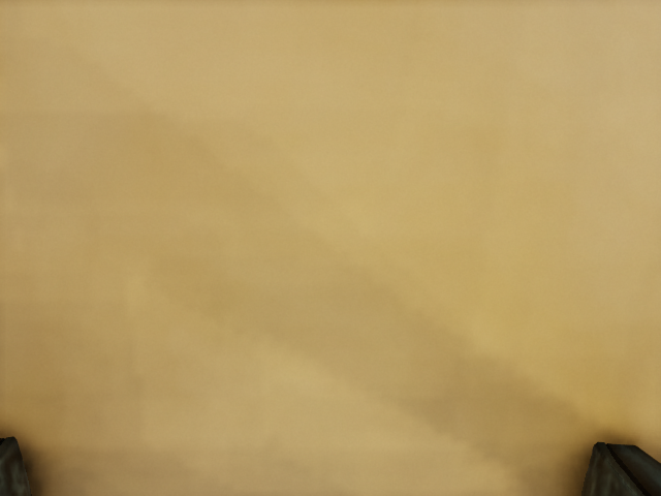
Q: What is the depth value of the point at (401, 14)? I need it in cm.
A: Looks like 6.9 cm.
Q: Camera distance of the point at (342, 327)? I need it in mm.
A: Somewhere near 85 mm.
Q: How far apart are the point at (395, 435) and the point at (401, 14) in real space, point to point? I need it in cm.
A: Around 4.9 cm.
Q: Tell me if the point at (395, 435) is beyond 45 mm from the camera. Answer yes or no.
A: yes
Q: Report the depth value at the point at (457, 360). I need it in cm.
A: I'd estimate 8.8 cm.
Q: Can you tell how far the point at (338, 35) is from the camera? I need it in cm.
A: Around 7.0 cm.
